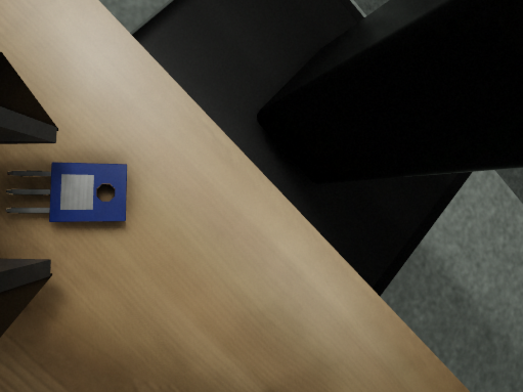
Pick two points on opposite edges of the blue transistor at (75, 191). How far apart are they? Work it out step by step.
Actual size ~ 5.0 cm
Edges: (6, 190), (126, 193)
Apparent size = sqrt((126 - 6)**2 + (193 - 190)**2) = 120 px
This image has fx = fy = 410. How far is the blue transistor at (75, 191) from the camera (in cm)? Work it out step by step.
Distance from the camera = focal length * actual size / apparent size = 410 * 5.0 / 120 = 17.1 cm
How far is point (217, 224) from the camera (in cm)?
21.1
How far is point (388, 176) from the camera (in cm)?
47.1
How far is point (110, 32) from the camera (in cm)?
20.3
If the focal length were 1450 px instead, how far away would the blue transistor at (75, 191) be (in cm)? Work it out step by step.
Distance from the camera = focal length * actual size / apparent size = 1450 * 5.0 / 120 = 60.4 cm
